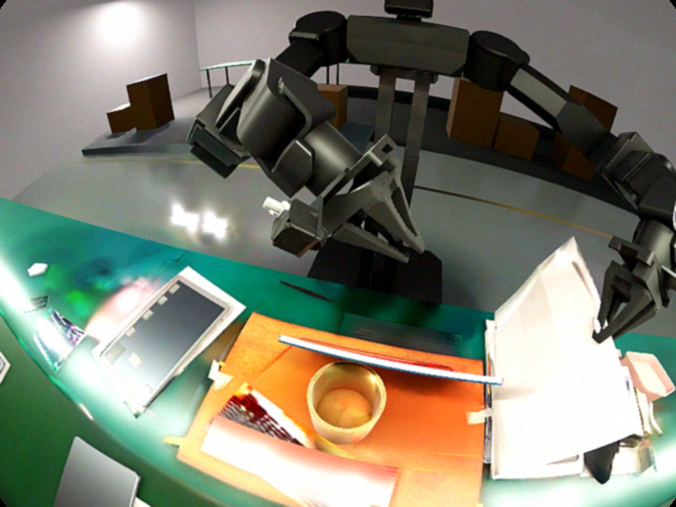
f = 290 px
What's the as-the-crow-flies distance from the open cylinder at (354,414) to the pink container at (642,363)?
Answer: 67.5 centimeters.
Can you see whether the framed panel at (150,365) or pixel (242,479) is farther from the camera?
Answer: The framed panel at (150,365).
Give me the range from the camera to the white sheet at (565,381).
Answer: 23.2 centimeters.
